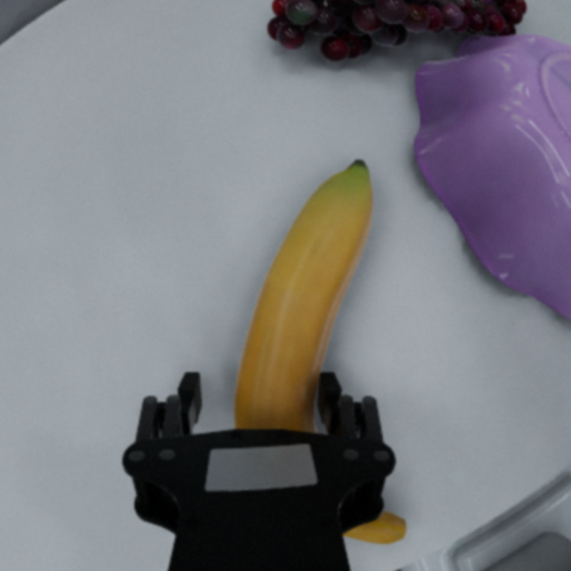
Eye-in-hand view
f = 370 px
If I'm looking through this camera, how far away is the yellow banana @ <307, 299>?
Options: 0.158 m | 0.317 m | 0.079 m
0.158 m
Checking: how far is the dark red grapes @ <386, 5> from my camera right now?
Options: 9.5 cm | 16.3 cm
16.3 cm
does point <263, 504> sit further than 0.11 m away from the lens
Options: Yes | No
No
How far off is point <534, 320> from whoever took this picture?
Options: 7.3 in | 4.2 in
7.3 in
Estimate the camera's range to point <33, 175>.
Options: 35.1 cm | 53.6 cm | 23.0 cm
23.0 cm
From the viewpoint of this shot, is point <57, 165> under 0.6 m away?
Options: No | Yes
Yes
